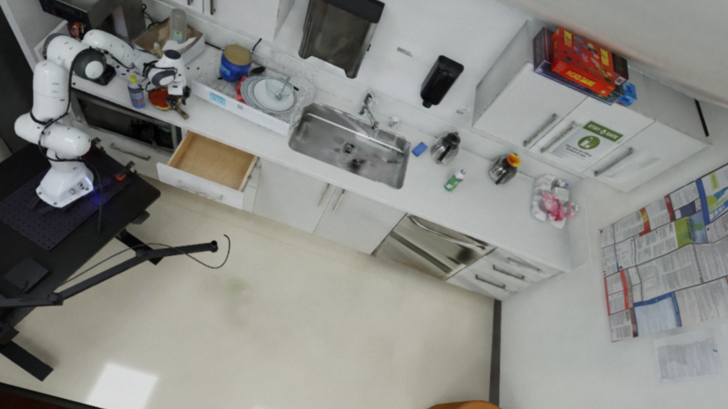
Q1. Range to the cupboard door located at column 530, row 106?
A1. 1.97 meters.

Q2. Which is farther out, the red game box located at column 588, row 65 or the drawer located at column 491, row 252?
A2. The drawer.

Q3. How do the dishwasher door located at column 438, row 253 and the white dish rack located at column 215, row 96 compare, which is closer to the camera?
A3. The white dish rack.

Q4. For this image, is the camera closer to the point at column 99, row 86 or not, when compared with the point at column 174, row 201?
A4. Yes.

Q5. Can you measure the red game box located at column 588, row 65 to the dishwasher door located at column 438, row 253?
A5. 1.46 meters.

Q6. Compared with the point at column 210, row 269, is the point at column 516, row 141 closer to the camera?
A6. Yes.

